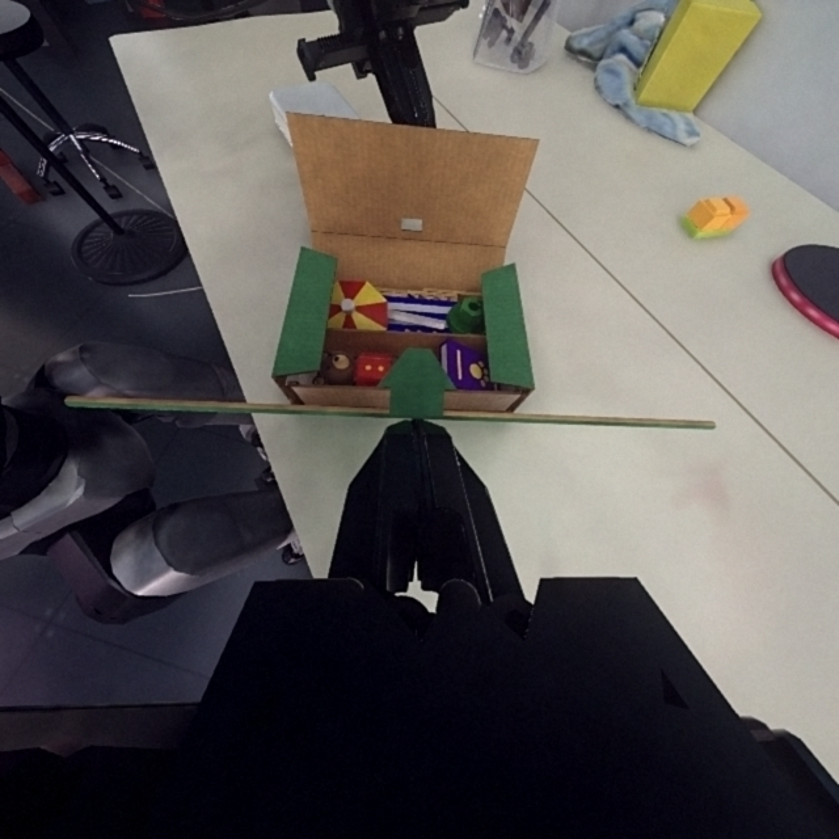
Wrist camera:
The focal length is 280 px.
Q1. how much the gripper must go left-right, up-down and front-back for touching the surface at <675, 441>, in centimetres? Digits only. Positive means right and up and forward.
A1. (24.0, -9.0, 10.6)

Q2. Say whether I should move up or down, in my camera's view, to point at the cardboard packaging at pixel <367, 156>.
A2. up

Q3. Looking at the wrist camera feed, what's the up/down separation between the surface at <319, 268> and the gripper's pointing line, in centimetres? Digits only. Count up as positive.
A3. 4.5

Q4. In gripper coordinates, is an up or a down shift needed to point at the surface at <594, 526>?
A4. down

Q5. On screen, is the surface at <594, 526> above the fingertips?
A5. no

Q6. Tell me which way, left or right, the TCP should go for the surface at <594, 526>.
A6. right

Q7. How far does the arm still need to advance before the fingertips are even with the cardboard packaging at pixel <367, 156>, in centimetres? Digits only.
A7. 20.7

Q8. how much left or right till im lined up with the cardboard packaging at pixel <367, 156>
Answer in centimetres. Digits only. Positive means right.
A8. -2.8

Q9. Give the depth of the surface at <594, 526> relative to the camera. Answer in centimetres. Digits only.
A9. 21.9

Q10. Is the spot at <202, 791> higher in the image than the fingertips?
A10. no

